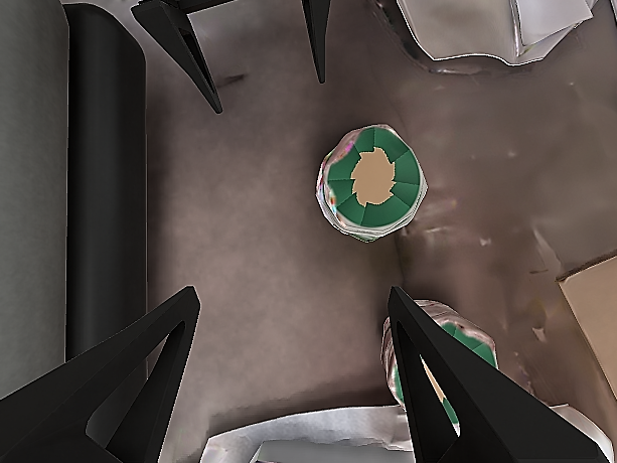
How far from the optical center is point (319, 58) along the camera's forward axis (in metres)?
0.21

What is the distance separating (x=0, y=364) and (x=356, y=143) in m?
0.27

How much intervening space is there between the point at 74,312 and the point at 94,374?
18.3 cm

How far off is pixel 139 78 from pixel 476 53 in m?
0.34

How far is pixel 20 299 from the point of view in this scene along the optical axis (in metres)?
0.16

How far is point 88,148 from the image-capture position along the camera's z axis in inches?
8.66

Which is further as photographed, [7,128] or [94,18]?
[94,18]

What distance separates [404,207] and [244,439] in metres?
0.30

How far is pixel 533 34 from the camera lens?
0.26 m

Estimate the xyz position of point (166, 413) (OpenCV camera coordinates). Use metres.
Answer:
(-0.053, 0.069, 0.105)

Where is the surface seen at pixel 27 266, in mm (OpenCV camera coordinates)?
(-164, 20, 168)

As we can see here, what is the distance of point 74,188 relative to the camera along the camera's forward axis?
0.22 m

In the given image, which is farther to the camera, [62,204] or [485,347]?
[485,347]

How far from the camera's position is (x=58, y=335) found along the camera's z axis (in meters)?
0.19

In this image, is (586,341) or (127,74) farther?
(586,341)

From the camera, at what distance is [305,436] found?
0.30 metres

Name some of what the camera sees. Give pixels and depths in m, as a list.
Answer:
- green wafer packet (377,189): 0.229 m

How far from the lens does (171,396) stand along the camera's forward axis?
10.8cm
